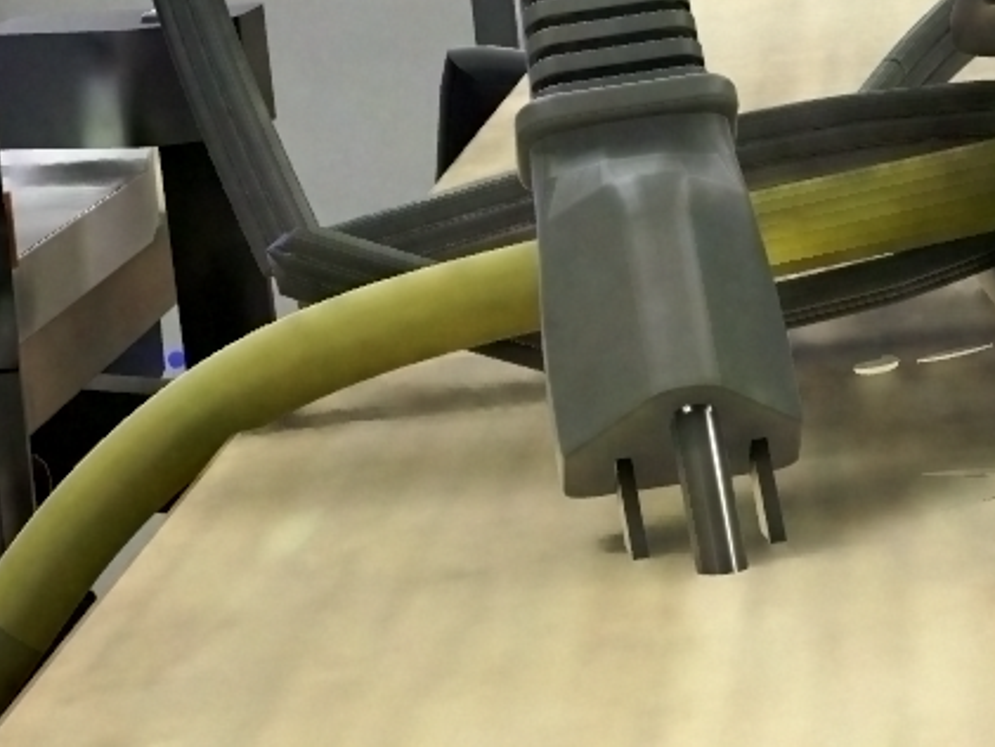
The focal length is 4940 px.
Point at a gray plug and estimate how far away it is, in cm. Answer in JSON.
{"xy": [691, 405], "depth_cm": 44.7}
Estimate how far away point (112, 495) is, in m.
0.556
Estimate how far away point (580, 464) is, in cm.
45.5
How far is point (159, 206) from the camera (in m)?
1.026
